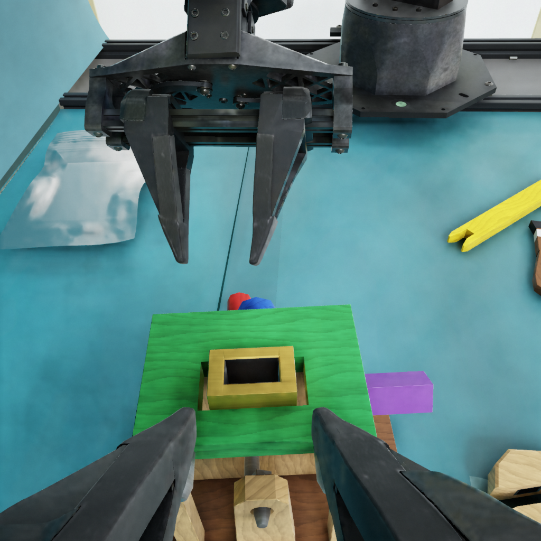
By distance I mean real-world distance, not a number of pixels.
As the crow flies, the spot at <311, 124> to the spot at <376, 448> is 20 cm.
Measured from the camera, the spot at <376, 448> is 11 cm away.
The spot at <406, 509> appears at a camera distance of 9 cm.
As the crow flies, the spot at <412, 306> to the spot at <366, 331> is 4 cm.
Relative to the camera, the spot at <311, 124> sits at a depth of 27 cm.
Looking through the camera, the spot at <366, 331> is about 35 cm away.
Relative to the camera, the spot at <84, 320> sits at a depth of 36 cm.
